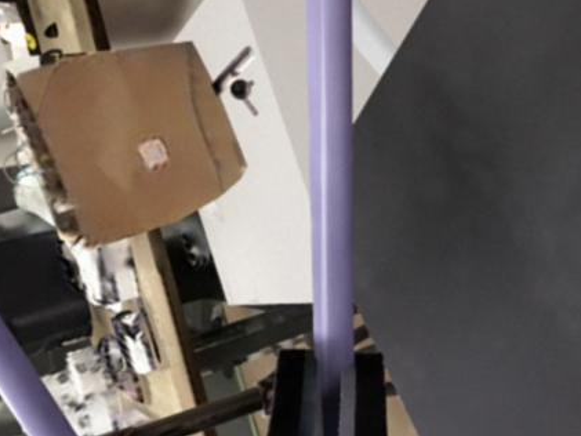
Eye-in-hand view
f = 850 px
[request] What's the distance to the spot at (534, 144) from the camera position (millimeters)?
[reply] 494
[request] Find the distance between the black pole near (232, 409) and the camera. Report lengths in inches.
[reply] 30.3
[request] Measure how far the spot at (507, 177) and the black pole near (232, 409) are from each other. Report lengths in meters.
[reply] 0.369
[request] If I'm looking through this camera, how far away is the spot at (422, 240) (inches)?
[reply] 24.3
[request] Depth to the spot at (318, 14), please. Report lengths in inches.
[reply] 4.7
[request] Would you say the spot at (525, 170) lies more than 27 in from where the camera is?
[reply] No.
